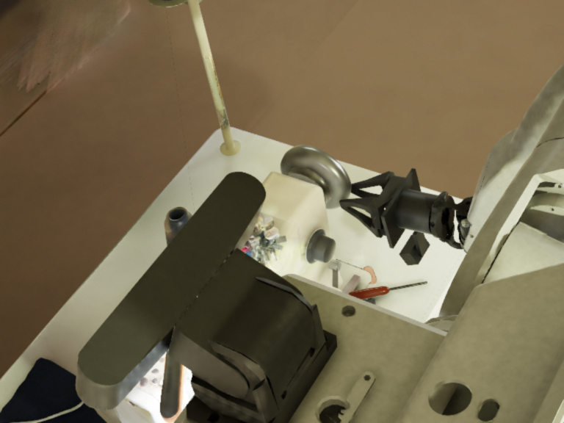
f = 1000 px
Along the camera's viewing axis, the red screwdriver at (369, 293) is 155 cm out.
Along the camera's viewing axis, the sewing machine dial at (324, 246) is 144 cm out.
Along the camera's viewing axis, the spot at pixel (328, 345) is 66 cm out.
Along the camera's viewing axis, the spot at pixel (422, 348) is 65 cm out.
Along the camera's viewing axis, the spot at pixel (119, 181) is 298 cm out.
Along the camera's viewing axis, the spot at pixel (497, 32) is 319 cm out.
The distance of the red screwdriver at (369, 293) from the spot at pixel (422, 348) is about 90 cm.
